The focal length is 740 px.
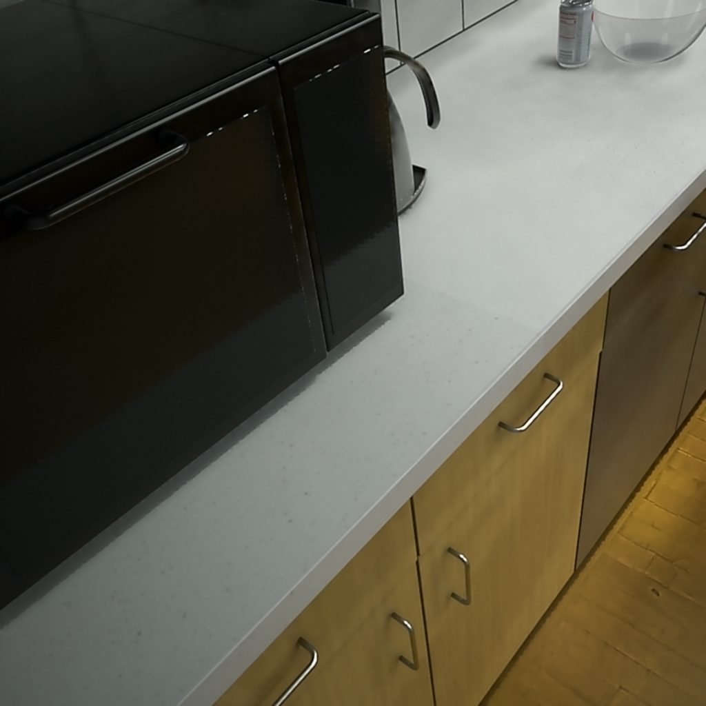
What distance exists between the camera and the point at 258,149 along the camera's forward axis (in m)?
0.595

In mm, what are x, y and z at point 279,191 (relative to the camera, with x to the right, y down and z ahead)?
(-62, -137, 628)

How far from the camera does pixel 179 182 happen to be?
0.552 meters

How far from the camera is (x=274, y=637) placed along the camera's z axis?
1.983 ft

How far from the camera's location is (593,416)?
3.742 feet

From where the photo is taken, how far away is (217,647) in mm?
568

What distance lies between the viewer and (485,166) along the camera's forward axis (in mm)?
1082

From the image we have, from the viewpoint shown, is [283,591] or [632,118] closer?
[283,591]

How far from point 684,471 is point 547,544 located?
64.8 centimetres

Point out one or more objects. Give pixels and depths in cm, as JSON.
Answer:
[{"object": "soda can", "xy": [578, 15], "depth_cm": 124.8}]

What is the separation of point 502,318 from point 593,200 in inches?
10.70

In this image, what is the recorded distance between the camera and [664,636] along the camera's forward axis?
1406 mm

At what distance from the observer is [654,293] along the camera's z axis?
3.744 feet

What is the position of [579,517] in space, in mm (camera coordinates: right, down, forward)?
(395, 287, 1298)

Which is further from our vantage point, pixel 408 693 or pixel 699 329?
pixel 699 329

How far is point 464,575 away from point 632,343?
45.6cm

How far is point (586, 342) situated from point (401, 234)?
0.283 metres
